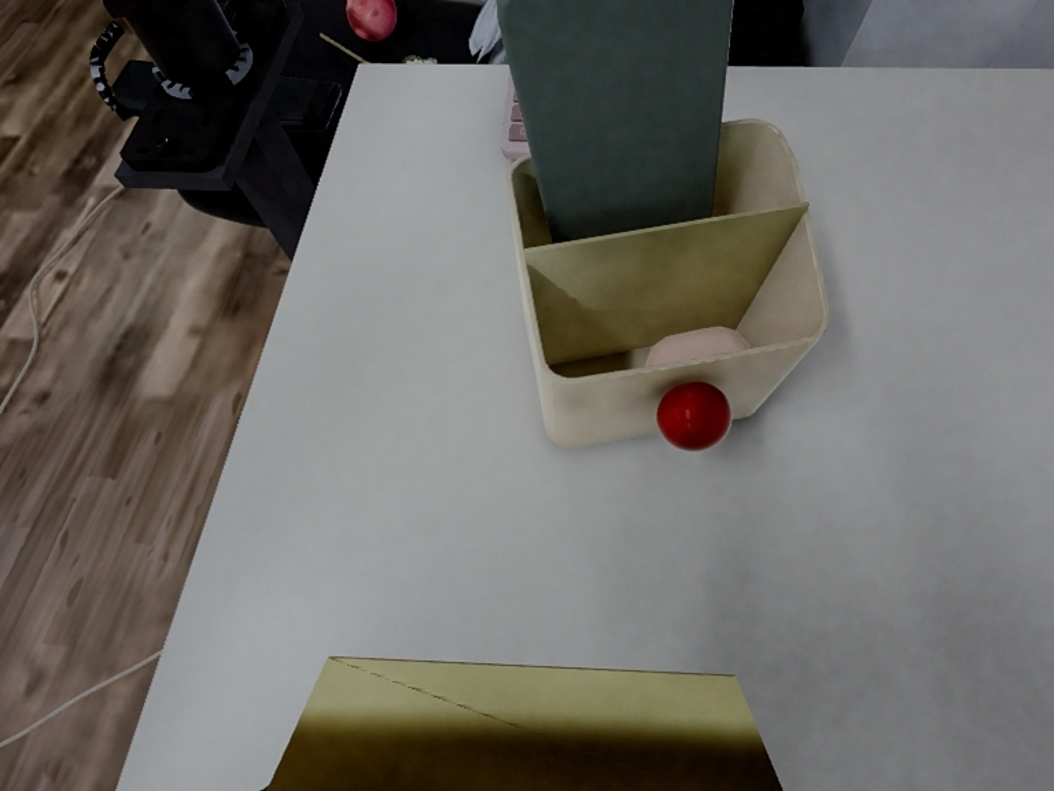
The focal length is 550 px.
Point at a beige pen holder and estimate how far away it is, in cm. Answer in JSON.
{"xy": [611, 305], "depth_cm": 26.9}
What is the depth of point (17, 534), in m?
1.099
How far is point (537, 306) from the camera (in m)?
0.260
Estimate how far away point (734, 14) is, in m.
0.870
